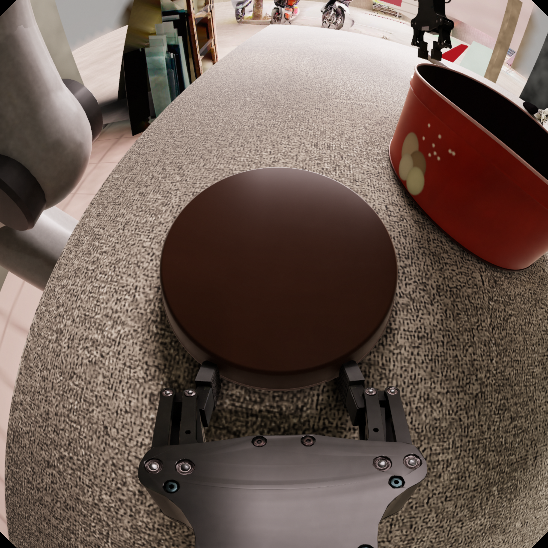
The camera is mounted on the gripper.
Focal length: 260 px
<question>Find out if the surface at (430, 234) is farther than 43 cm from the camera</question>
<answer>no</answer>
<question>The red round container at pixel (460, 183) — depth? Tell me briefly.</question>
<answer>Estimated at 14.1 cm.</answer>
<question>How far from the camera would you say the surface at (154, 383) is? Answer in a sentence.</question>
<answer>I'd say 13.0 cm.</answer>
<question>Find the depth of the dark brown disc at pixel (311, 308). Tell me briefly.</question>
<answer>13.0 cm or so.</answer>
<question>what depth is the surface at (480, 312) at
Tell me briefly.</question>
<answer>14.9 cm from the camera.</answer>
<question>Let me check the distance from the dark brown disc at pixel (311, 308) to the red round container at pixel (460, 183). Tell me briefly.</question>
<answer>Estimated: 13.9 cm.</answer>
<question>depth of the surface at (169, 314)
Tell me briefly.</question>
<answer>About 13.2 cm from the camera.</answer>
